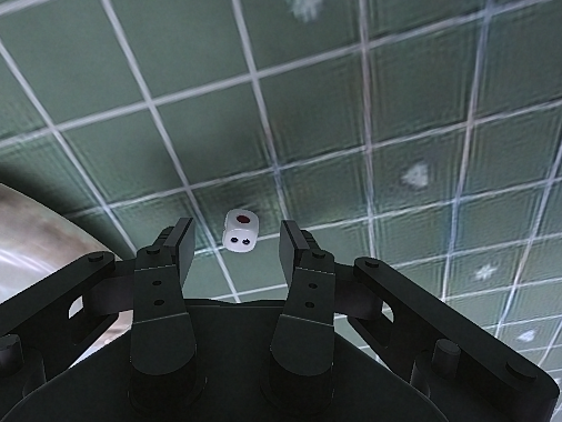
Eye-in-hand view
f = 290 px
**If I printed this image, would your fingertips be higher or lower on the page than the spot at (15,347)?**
higher

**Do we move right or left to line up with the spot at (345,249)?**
right

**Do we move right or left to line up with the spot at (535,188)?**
right

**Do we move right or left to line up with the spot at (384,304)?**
right

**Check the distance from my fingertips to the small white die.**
0.5 in

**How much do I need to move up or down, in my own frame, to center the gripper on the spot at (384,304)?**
3.0 in down

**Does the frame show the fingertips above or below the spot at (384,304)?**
above

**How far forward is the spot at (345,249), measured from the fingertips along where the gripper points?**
1.1 in

